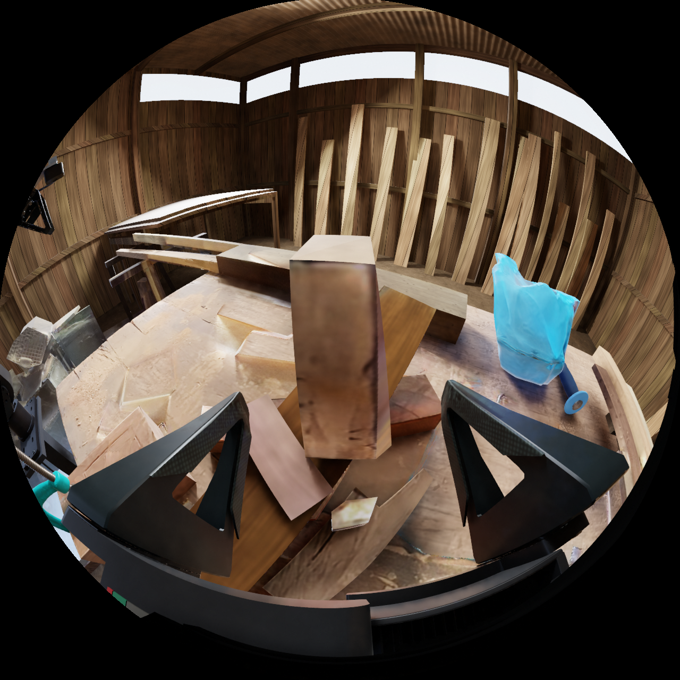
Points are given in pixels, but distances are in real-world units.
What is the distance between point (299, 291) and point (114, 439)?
308 millimetres

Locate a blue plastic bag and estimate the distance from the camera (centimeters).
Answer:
[544,342], 29.7 centimeters

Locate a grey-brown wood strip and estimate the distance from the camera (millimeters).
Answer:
(324, 580), 126 millimeters

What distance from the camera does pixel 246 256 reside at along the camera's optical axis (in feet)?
1.890

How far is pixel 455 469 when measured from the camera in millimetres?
79

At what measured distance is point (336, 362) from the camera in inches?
4.22

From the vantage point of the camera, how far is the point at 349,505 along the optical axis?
0.160 meters

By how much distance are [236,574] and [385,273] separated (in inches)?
21.74

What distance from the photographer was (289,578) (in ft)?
0.407

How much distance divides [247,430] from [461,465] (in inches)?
3.64

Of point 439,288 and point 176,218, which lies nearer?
point 439,288

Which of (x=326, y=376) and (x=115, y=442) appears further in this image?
(x=115, y=442)

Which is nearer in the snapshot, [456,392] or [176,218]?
[456,392]

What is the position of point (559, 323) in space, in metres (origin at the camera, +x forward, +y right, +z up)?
(0.270, 0.364, 0.027)

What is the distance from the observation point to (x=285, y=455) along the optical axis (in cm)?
17.8

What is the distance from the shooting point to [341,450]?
167mm

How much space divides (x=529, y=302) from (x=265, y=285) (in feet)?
1.897

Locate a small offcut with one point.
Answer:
(362, 512)

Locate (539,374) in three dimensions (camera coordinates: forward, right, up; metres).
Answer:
(0.316, 0.360, -0.063)

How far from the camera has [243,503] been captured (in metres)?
0.154
